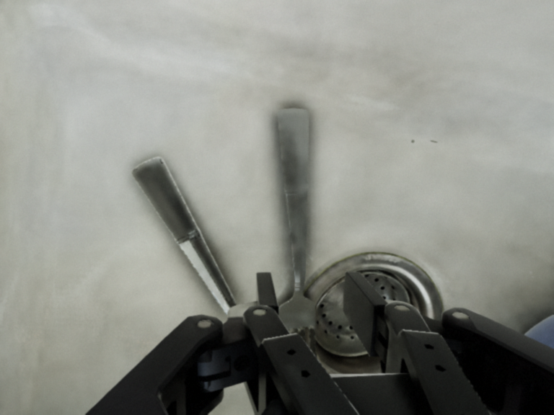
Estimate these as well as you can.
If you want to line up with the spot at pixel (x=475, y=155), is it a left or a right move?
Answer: right
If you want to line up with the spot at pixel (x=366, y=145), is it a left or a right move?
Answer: right
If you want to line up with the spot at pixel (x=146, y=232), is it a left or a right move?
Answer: left
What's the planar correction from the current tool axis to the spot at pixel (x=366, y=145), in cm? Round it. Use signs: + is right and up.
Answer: (5, 7)
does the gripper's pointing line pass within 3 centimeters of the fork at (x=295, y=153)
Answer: No.
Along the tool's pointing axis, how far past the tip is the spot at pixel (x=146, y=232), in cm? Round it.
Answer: 6
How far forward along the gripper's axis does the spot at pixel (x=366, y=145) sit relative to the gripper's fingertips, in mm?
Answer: 68
